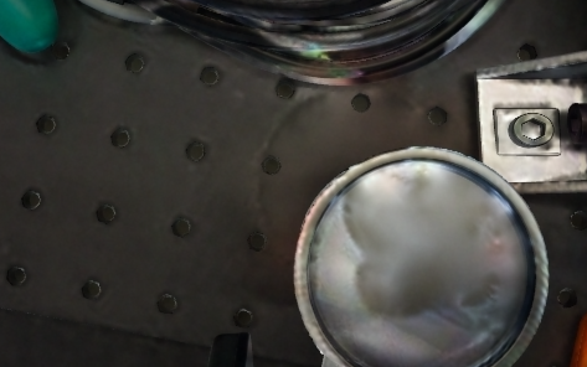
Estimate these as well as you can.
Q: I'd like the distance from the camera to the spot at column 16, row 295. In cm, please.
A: About 25.4 cm.
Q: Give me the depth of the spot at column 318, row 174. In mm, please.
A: Depth: 253 mm.
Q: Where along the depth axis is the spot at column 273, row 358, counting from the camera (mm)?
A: It's roughly 252 mm from the lens.
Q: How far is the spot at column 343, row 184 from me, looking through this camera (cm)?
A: I'd estimate 19.7 cm.
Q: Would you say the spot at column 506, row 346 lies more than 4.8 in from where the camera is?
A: yes
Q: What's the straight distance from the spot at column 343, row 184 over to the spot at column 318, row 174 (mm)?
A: I get 56 mm.
